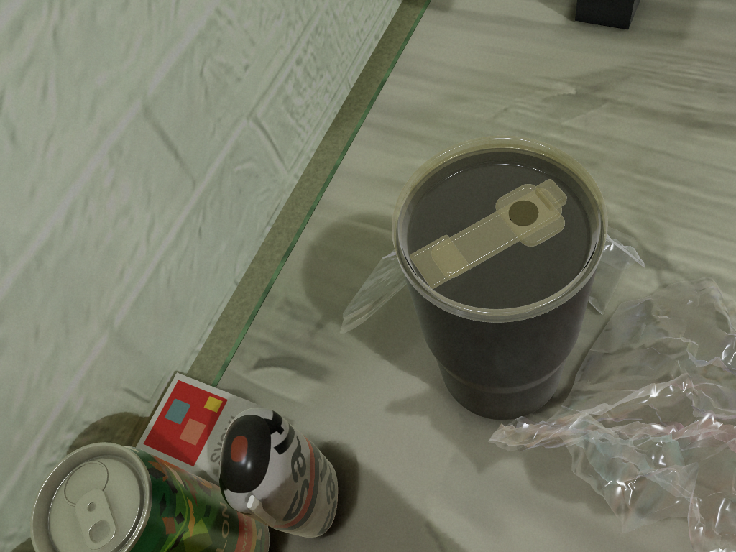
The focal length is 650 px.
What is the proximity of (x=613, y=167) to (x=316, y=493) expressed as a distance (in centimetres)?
29.8

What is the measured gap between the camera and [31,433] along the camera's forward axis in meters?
0.329

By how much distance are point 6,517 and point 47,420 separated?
52 mm

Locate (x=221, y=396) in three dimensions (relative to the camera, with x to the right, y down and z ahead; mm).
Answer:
(-85, 70, 376)

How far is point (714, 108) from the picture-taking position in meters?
0.460

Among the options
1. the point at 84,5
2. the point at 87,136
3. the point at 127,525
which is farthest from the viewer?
the point at 87,136

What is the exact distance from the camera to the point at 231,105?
39.6 cm

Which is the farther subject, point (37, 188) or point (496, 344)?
point (37, 188)

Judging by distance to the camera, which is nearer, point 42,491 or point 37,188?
point 42,491

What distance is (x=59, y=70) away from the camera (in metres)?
0.281

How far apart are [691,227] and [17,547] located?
1.442 feet

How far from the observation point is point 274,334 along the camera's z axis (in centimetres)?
44.2

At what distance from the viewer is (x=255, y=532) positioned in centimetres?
35.1

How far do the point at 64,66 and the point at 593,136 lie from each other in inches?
13.71

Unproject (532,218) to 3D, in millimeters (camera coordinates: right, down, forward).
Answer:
(67, -23, 263)

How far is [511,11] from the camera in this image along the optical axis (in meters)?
0.542

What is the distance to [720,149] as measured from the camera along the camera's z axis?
44.4 cm
